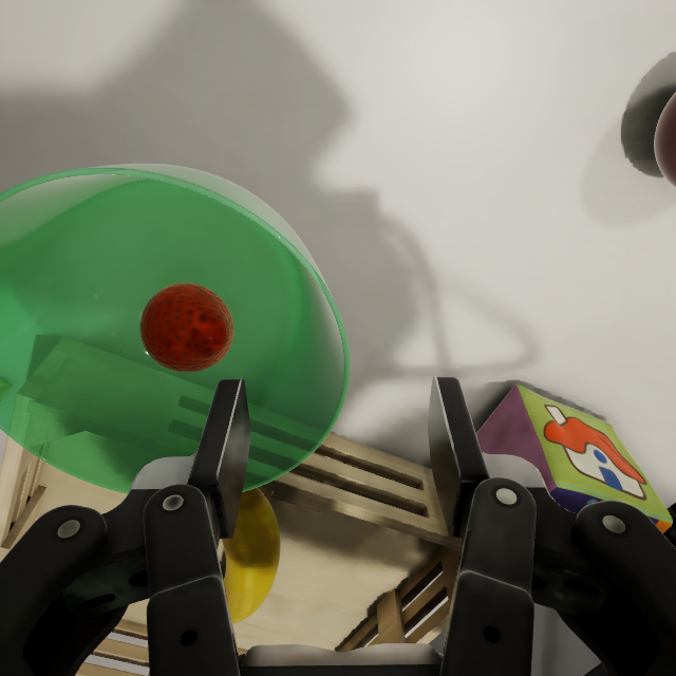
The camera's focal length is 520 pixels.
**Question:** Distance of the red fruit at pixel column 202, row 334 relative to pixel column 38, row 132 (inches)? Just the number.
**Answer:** 4.6

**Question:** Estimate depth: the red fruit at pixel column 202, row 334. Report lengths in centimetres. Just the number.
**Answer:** 22.7

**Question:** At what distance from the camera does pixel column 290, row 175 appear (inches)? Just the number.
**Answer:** 9.5

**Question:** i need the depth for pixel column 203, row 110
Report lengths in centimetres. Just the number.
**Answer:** 22.6

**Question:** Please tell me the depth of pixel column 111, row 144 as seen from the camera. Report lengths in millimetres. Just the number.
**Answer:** 234

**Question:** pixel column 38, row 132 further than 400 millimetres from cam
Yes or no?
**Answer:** No

